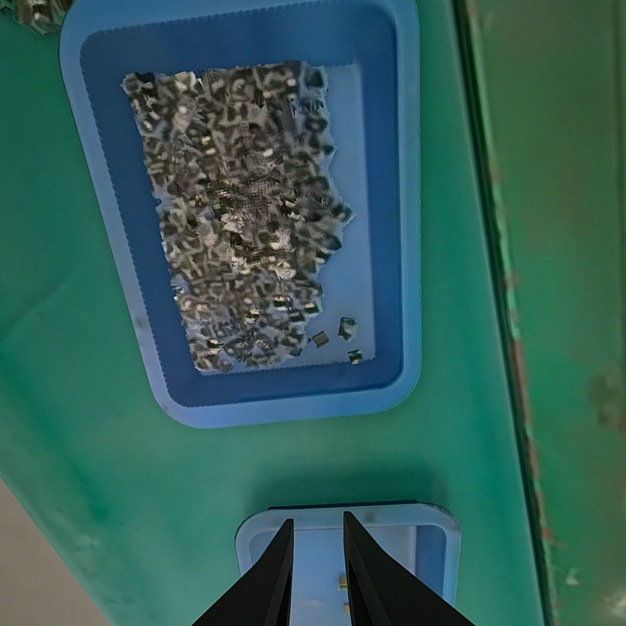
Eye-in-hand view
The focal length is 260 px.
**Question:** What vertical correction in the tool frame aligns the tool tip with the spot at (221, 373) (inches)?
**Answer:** Up 2.3 inches

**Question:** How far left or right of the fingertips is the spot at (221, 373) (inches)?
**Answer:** Left 1.9 inches

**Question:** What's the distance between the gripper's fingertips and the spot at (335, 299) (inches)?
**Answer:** ~3.8 inches

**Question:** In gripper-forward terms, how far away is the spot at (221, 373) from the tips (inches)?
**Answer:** ~0.9 inches

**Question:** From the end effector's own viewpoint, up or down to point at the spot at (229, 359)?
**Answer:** Up

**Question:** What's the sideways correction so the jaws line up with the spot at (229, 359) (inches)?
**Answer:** Left 1.7 inches

